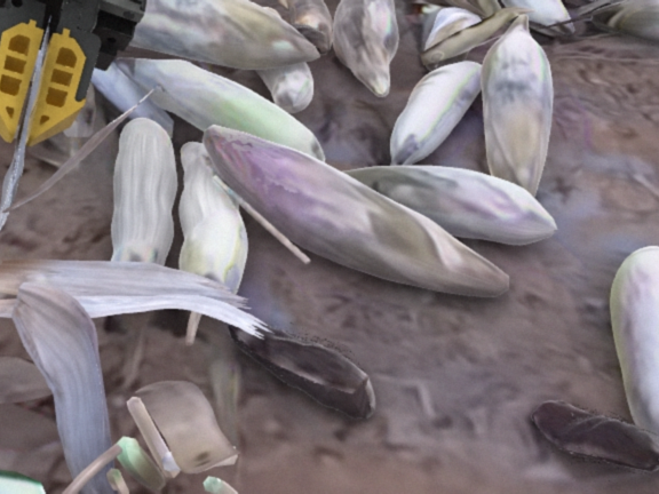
Operator: What distance separates the grey ear near (523,61) from the pink ear near (274,190)?
A: 28.2 cm B: 40.3 cm C: 19.7 cm D: 57.6 cm
Robot: A: 28.2 cm
Operator: Is it the white ear near (140,215) or the grey ear near (523,61) that's closer to the camera?
A: the grey ear B: the white ear
Robot: B: the white ear
Operator: Estimate the distance from the camera to the spot at pixel (160,419).
A: 26.4 cm B: 51.8 cm
Robot: A: 26.4 cm
